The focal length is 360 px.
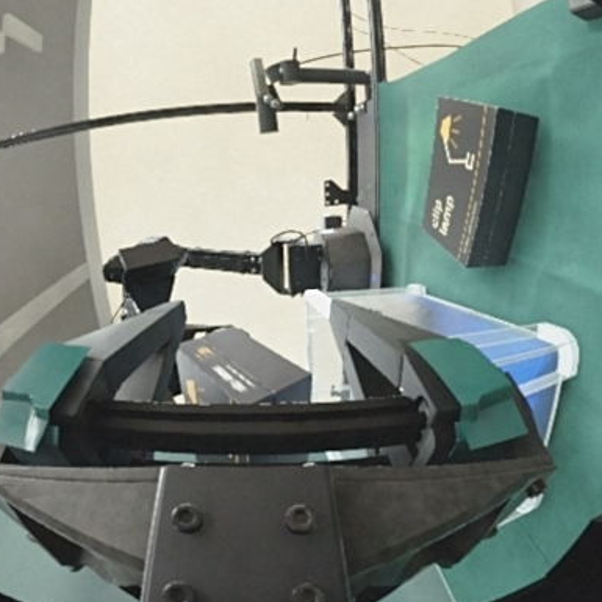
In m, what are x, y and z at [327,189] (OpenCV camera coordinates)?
(0.054, -0.218, 0.690)

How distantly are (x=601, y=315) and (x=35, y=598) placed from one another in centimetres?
82.3

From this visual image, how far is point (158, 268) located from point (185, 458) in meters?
0.563

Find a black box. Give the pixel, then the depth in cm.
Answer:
(462, 202), 29.1 cm

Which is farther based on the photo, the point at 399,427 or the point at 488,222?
the point at 488,222

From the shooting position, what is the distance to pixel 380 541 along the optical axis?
0.048 meters

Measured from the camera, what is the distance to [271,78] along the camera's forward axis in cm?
51.3

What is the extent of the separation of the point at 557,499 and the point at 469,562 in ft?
0.645

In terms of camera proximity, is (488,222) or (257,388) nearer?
(257,388)

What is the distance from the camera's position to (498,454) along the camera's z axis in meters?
0.081

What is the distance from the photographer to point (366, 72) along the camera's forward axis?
53.1cm

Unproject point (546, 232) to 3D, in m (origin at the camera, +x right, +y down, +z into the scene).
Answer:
(0.205, -0.054, 0.251)

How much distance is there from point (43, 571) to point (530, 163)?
886 mm

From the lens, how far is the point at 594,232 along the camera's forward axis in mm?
200

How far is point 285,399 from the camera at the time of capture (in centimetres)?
20.8

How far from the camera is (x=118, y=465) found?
0.089 m

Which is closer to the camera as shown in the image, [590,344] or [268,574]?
[268,574]

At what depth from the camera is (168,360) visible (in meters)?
0.137
